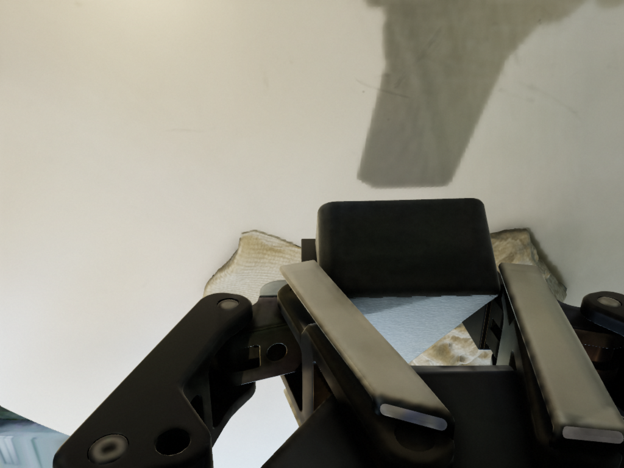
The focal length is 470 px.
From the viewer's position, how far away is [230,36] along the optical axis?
0.24 m

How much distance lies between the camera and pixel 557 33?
0.796 feet

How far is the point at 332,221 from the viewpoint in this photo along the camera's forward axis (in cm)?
13.3

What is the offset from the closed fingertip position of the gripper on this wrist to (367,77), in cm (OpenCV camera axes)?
(0.5, -9.6, 8.3)

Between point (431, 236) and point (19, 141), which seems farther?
point (19, 141)

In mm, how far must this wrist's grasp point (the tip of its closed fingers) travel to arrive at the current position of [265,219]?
168

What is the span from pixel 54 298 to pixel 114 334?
0.06 m

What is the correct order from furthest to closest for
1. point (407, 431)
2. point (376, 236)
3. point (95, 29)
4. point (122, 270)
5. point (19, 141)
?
point (122, 270)
point (19, 141)
point (95, 29)
point (376, 236)
point (407, 431)

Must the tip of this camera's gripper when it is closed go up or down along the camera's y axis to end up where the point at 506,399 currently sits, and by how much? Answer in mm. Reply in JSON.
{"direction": "down", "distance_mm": 21}

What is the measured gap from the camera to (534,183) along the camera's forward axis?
1.034ft

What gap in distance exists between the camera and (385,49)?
245 millimetres

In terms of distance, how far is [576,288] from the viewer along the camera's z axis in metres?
0.40

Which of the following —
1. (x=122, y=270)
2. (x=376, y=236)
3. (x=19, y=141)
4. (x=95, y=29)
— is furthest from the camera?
(x=122, y=270)

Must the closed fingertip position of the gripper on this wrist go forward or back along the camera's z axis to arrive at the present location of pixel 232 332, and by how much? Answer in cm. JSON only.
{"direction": "back", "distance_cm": 6.2}

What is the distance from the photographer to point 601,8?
235 mm

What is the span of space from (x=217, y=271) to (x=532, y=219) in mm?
237

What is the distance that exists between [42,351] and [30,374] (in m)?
0.05

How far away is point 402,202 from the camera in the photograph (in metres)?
0.14

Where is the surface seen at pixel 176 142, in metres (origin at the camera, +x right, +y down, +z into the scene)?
(-0.081, -0.055, 0.281)

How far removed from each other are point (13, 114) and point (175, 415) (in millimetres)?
252

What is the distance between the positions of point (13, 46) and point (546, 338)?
0.27 m

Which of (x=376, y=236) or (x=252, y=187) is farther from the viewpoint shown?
(x=252, y=187)

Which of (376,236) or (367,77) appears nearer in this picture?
(376,236)

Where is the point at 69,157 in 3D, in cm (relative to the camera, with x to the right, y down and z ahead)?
(-14.7, -4.6, 28.6)

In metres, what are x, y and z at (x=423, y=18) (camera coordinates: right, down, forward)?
(0.055, -0.107, 0.235)

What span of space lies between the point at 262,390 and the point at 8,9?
41.1 cm

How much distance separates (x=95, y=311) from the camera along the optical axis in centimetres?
39.9
